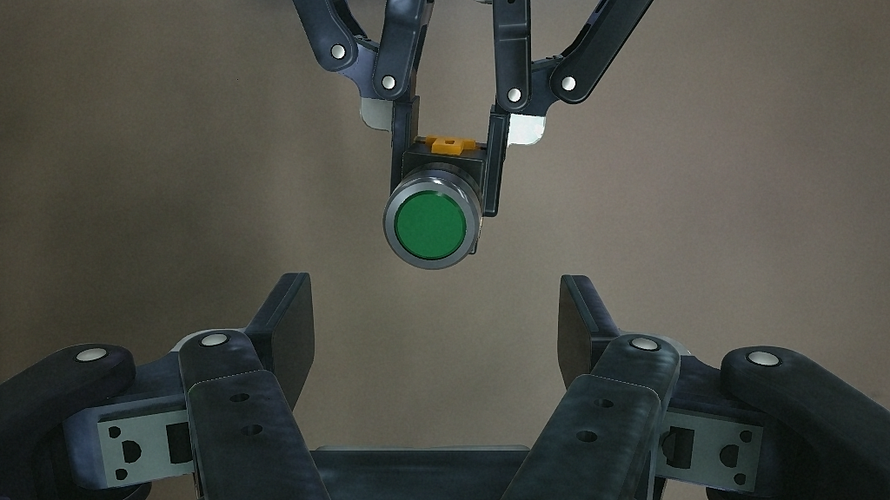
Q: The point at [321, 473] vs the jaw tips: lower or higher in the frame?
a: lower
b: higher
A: a
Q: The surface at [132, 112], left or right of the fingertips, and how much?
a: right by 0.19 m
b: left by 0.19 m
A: b
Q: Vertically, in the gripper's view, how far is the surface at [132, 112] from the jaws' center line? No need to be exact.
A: Up by 0.02 m
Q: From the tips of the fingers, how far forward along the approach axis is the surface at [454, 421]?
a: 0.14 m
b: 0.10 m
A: a
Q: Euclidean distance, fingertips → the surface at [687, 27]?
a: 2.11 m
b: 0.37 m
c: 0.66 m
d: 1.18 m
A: b
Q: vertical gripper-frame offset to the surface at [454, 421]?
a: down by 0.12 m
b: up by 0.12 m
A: a
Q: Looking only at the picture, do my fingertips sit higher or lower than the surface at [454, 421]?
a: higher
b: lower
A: a
